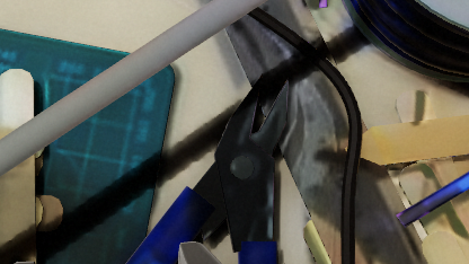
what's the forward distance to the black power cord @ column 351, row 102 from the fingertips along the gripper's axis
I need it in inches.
It's 4.3 inches.

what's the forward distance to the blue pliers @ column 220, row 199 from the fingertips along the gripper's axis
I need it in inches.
It's 3.8 inches.

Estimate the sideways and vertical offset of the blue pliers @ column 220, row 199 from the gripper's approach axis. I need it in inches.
It's 1.3 inches right and 2.3 inches down in the gripper's frame.

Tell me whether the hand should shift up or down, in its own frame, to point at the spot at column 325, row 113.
In the gripper's frame, pointing straight at the spot at column 325, row 113 requires the gripper to move down.

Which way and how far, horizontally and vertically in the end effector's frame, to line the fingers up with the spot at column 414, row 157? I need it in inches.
The alignment correction needed for the spot at column 414, row 157 in the end effector's frame is 3.5 inches right and 2.0 inches down.

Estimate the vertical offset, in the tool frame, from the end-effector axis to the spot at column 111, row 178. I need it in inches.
The gripper's vertical error to the spot at column 111, row 178, expressed in its own frame, is 2.3 inches down.

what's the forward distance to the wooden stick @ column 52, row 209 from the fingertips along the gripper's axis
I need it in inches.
It's 4.0 inches.

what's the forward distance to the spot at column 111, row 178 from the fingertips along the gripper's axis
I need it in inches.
It's 4.3 inches.

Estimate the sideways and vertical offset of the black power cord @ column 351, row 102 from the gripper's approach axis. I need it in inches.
Move 2.8 inches right and 1.5 inches down.

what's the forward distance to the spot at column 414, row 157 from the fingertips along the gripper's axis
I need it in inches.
It's 4.1 inches.

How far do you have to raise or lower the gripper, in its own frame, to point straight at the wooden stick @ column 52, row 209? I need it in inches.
It's 2.5 inches down.

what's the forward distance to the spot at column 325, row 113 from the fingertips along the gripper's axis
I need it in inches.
It's 4.5 inches.

